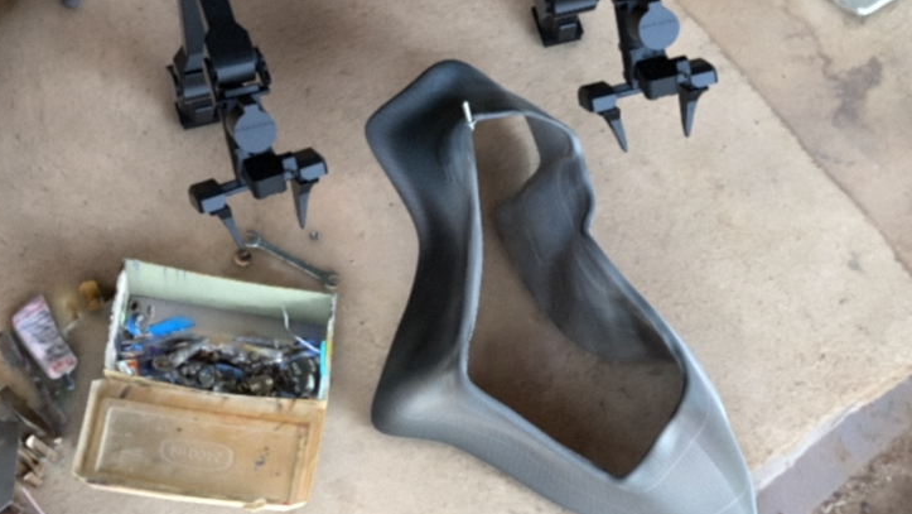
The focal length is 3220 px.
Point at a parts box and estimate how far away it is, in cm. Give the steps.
Pixel: (167, 455)
Opposite edges: (103, 371), (325, 410)
Apparent size = √((325 − 103)² + (410 − 371)²) = 225 px
Real size ≈ 31.3 cm
Distance from the camera = focal length × real size / apparent size = 3220 × 31.3 / 225 = 447.9 cm
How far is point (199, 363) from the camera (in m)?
4.583
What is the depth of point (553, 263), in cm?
460.4
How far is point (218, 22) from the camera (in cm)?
433.2
